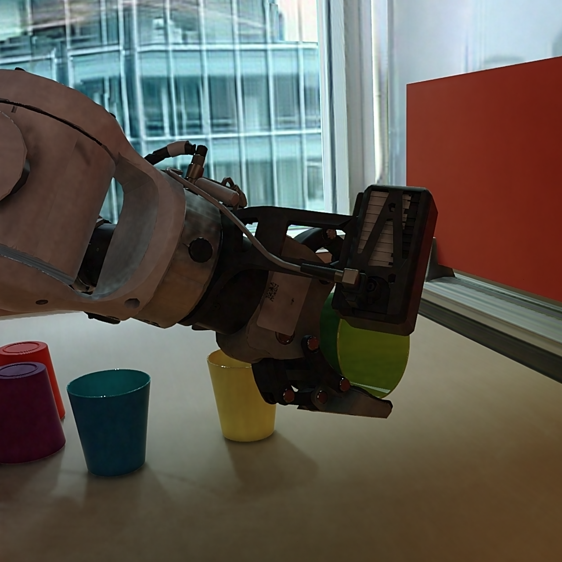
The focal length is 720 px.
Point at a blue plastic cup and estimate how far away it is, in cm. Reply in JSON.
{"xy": [113, 434], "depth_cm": 63.3}
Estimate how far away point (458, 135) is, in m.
1.099
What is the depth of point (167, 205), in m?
0.357
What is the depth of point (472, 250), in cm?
109.1
